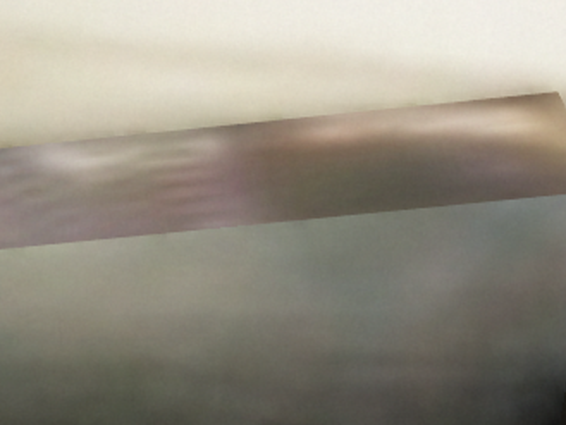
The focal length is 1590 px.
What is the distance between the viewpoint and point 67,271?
118 millimetres

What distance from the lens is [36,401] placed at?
0.407ft

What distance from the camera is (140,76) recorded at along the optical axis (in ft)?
0.423

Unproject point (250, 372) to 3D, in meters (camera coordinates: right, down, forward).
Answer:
(-0.003, 0.012, 0.124)

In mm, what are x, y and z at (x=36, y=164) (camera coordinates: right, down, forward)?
(-20, -4, 127)

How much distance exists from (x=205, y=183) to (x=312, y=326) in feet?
0.045

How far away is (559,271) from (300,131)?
2.3cm

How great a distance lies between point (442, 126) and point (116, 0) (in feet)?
0.091

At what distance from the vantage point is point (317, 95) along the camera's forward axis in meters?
0.131

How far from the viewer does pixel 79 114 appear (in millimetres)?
130

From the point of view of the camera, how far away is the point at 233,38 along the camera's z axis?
0.420 ft

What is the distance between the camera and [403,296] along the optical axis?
12.1 centimetres

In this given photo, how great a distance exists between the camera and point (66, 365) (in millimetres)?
122

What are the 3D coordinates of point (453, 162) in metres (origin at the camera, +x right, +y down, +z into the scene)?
(0.013, -0.004, 0.123)

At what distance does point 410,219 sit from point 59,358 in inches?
1.14

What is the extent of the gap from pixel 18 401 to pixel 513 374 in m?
0.039

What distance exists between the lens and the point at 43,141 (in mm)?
131
